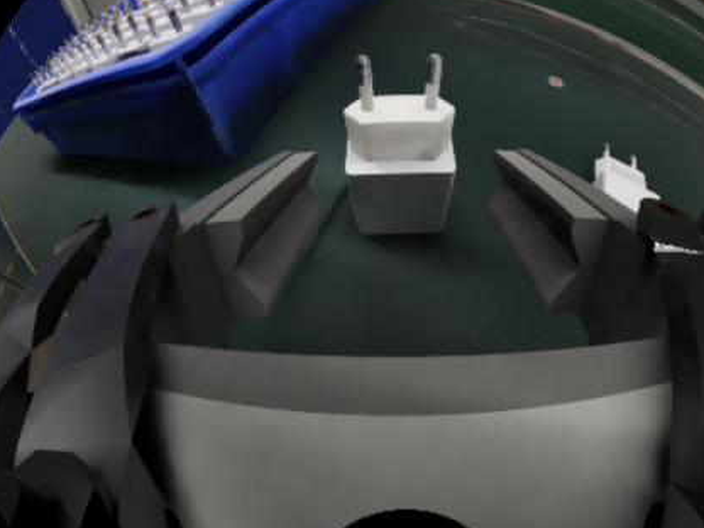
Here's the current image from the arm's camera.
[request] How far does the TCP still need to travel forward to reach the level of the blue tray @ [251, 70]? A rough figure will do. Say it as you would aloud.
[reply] Six centimetres
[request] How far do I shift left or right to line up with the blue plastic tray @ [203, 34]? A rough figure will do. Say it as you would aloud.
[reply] Left: eight centimetres
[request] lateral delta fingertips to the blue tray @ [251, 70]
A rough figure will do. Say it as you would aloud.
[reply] Left: eight centimetres
